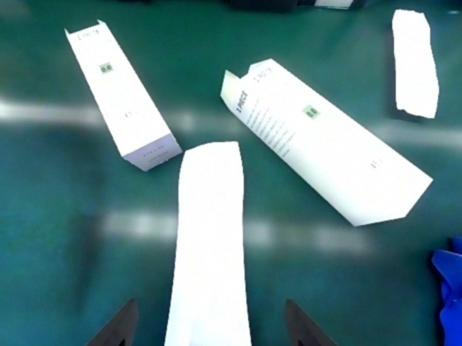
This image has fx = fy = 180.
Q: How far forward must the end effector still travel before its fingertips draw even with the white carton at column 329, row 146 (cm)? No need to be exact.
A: 7 centimetres
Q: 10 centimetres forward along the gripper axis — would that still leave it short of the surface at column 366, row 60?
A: yep
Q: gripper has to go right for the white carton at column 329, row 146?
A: yep
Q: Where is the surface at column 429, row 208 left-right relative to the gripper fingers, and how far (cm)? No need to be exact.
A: right 20 centimetres
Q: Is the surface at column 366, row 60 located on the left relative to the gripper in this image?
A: nope
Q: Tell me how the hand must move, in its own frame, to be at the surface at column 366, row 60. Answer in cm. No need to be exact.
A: right 20 centimetres, up 17 centimetres and forward 19 centimetres
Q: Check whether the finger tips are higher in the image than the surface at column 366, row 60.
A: nope
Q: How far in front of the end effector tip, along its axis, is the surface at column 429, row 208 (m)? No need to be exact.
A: 0.08 metres
